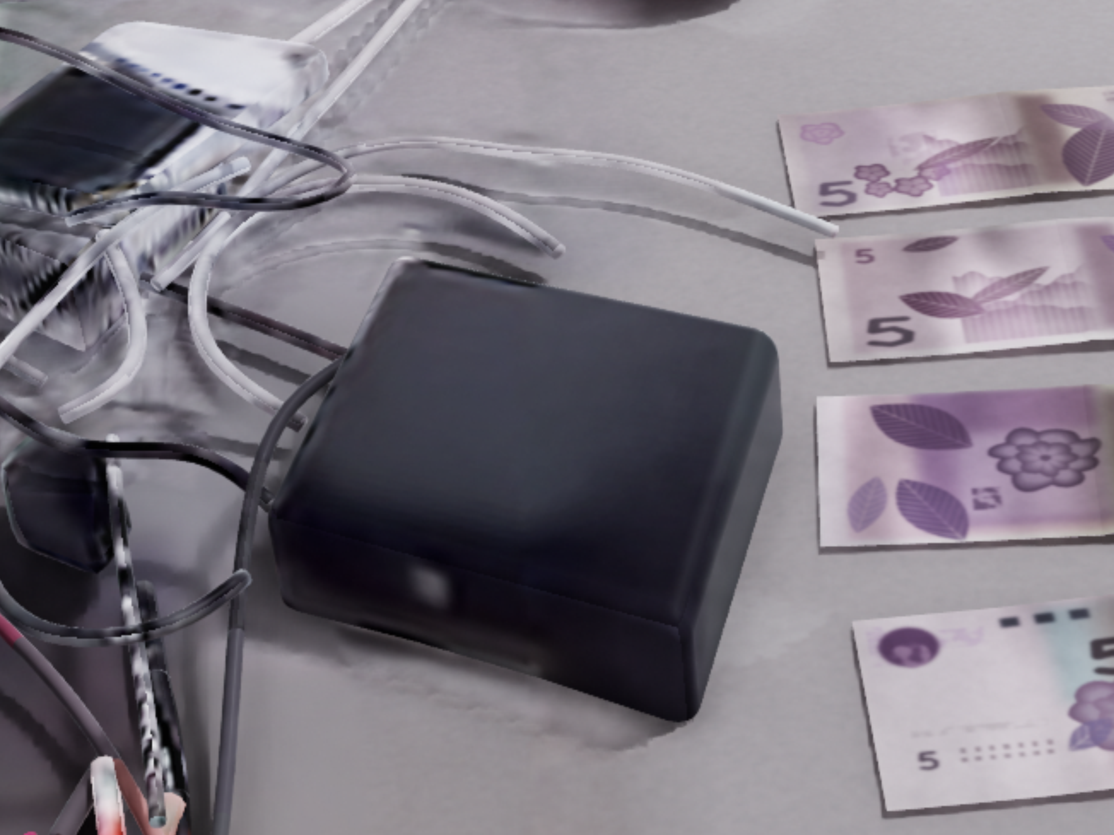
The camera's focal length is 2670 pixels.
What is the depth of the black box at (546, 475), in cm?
65.6
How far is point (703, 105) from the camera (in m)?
0.840
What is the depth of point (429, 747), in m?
0.591
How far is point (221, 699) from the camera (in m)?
0.610
